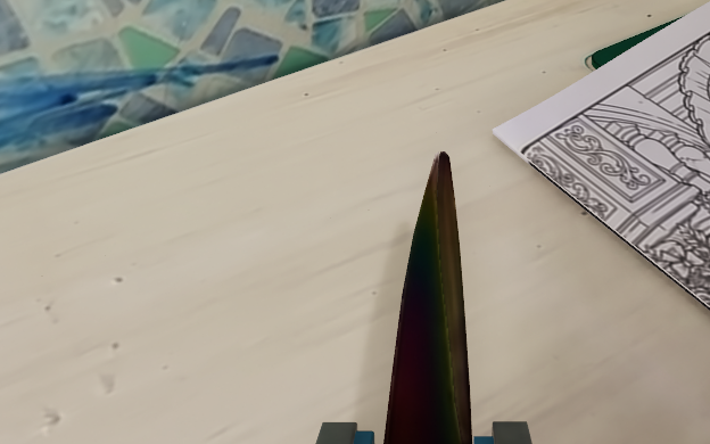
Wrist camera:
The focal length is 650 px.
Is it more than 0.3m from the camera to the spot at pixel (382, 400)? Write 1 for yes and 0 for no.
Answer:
0
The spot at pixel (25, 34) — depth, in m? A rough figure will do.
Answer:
0.22m
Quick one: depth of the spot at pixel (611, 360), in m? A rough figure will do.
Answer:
0.17m
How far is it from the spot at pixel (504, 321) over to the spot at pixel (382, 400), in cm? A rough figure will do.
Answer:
4cm
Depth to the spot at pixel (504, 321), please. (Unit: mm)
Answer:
181mm
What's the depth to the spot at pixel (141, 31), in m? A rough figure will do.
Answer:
0.24m
